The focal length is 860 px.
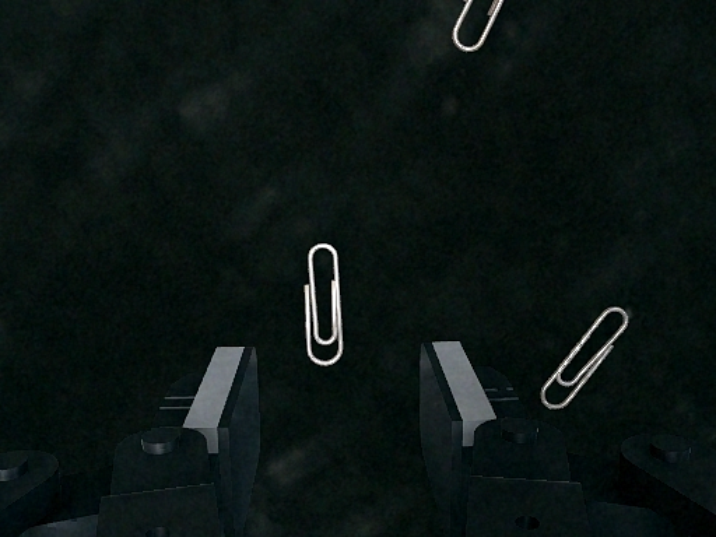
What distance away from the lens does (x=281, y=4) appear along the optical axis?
0.593ft

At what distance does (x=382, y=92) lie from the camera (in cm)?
18.6

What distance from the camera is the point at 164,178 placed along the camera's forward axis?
0.189 m

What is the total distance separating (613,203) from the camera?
0.194 metres

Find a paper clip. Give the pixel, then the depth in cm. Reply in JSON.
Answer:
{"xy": [336, 330], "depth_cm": 19.7}

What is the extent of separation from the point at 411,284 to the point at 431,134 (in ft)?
0.113

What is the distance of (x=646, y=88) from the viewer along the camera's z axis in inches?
7.40

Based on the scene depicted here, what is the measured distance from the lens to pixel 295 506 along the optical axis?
21.1 centimetres

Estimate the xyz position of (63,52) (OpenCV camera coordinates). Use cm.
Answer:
(-6.3, -4.6, 18.2)

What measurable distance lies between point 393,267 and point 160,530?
0.385 ft

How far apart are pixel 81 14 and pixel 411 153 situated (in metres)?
0.076

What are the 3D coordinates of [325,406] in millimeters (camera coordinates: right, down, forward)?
(-8, 33, 205)

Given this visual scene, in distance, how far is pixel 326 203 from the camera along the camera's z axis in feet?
0.630

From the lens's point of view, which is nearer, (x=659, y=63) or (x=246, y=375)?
(x=246, y=375)

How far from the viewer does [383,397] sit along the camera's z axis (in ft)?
0.671

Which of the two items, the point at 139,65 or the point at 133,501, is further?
the point at 139,65

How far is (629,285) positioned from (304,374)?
0.079 meters
